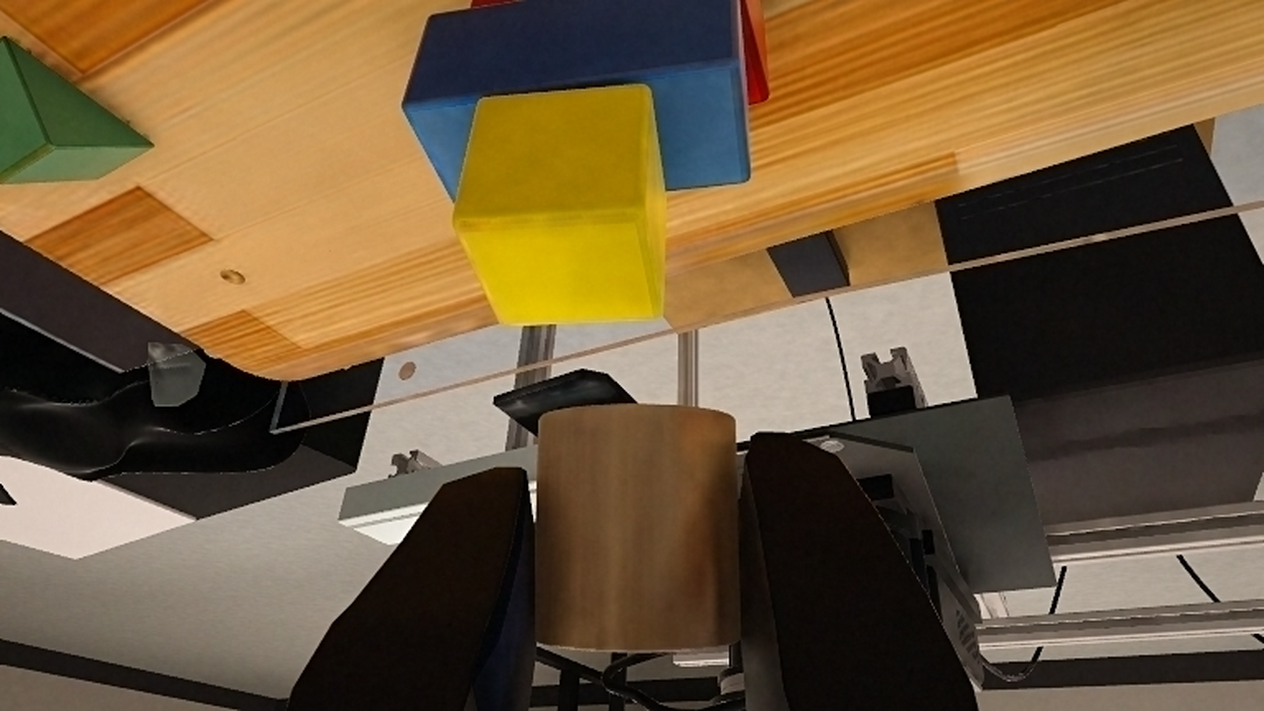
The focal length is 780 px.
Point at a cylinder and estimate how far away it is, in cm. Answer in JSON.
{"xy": [669, 568], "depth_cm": 9.5}
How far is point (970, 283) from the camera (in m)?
0.51
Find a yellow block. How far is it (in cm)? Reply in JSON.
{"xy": [598, 250], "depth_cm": 12.3}
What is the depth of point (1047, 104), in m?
0.20
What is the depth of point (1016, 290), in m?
0.50
